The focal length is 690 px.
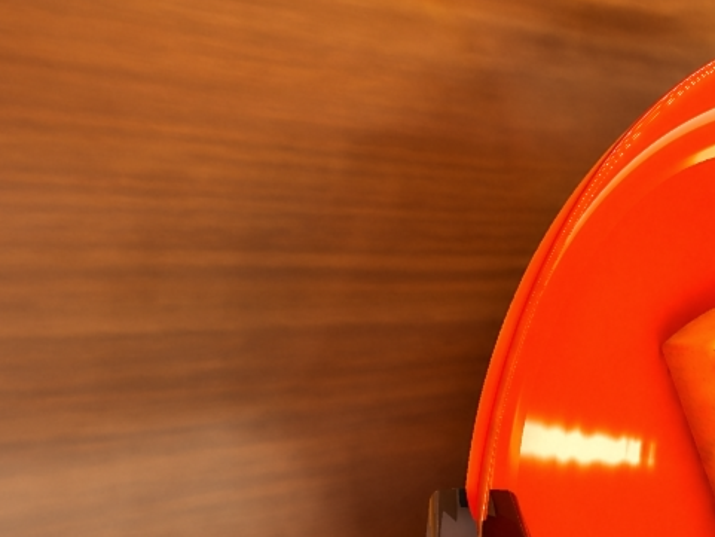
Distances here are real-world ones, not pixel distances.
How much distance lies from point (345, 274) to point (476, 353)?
41mm

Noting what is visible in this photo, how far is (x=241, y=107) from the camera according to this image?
0.145 metres

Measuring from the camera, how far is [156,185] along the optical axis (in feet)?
0.457

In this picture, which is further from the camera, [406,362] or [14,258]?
[406,362]

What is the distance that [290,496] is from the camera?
15.3cm

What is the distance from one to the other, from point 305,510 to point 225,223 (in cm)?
6.5

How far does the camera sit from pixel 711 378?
0.126 metres

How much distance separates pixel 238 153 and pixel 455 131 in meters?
0.053

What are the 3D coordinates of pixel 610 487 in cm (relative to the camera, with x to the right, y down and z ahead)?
(5.0, 4.3, 13.2)

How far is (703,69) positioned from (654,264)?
0.041m

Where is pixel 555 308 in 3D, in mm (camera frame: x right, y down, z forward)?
(37, 8, 127)

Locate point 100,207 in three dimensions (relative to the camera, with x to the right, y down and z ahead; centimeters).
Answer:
(-4.8, -1.1, 13.5)

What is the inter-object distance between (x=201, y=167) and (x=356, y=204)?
0.112ft

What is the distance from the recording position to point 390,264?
0.160 meters

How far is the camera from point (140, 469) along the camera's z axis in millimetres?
140

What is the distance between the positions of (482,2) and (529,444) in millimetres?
107

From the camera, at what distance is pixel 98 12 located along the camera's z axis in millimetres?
134

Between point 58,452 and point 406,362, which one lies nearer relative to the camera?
point 58,452

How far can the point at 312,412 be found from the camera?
0.154 meters

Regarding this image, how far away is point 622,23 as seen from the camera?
0.186m
